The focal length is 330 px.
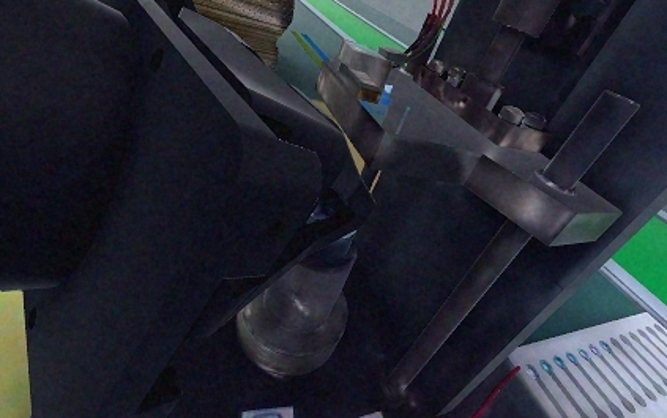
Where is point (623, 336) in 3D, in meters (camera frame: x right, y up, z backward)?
(0.258, -0.110, -0.286)

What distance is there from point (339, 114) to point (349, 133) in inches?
0.43

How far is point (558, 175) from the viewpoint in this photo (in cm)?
9.6

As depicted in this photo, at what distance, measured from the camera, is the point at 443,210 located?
17.3 cm

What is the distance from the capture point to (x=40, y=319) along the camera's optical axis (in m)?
0.07

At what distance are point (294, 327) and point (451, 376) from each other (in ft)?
0.27

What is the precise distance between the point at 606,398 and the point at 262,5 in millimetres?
544

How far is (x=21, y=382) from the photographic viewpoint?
0.500ft

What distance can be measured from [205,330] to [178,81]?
0.212 feet

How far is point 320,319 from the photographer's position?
0.17 m

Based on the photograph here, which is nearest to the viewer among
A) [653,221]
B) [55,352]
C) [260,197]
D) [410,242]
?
[260,197]

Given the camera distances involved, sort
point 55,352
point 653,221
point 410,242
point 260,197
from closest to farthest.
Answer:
point 260,197 < point 55,352 < point 410,242 < point 653,221

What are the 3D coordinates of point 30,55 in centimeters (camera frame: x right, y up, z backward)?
(-3.9, 2.0, -4.5)

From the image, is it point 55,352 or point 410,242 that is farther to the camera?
point 410,242

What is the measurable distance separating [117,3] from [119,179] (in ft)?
0.13

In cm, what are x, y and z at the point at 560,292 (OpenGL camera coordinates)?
(8.5, -3.0, -12.0)

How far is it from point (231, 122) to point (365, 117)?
0.07m

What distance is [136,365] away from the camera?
0.151 ft

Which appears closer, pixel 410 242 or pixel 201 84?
pixel 201 84

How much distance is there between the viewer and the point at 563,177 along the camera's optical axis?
0.314 feet

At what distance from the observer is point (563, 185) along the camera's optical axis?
9.7cm

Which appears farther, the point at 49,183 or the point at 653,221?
the point at 653,221

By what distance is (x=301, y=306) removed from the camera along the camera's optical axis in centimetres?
16.0
